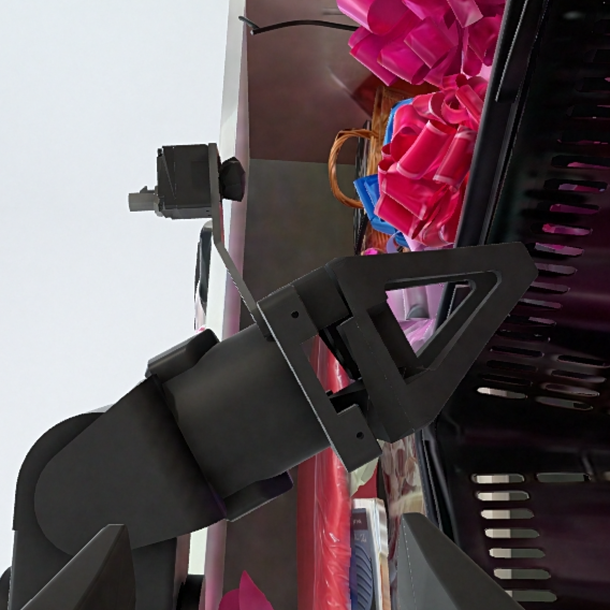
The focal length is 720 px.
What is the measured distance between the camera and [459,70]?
46.1 centimetres

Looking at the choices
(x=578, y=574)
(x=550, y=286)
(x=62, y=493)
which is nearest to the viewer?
(x=62, y=493)

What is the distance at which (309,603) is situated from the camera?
0.829 metres

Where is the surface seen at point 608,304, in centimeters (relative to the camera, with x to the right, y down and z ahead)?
(19.4, 0.0, 46.5)

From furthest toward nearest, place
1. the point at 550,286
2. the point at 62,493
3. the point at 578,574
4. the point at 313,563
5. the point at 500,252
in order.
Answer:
the point at 313,563
the point at 550,286
the point at 578,574
the point at 500,252
the point at 62,493

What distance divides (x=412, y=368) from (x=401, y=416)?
0.019m

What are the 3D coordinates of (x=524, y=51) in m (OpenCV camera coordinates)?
(0.110, -0.127, 0.363)

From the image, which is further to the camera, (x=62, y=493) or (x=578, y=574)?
(x=578, y=574)

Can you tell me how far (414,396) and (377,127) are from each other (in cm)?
67.6

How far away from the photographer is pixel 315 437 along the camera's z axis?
266 mm

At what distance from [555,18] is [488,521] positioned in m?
0.324

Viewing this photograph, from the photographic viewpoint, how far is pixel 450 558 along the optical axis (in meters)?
0.089

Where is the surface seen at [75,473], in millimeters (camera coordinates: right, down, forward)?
(-78, 57, 244)

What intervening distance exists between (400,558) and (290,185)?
1.111 metres

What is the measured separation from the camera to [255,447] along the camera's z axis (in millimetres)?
259

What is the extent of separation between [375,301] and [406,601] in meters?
0.157

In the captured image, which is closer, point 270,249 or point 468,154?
point 468,154

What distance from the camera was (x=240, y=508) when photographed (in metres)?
0.268

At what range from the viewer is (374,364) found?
0.827ft

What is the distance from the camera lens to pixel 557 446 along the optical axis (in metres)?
0.548

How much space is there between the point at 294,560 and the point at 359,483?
38.7 centimetres

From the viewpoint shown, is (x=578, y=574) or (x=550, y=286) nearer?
(x=578, y=574)

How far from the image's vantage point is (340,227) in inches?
46.52
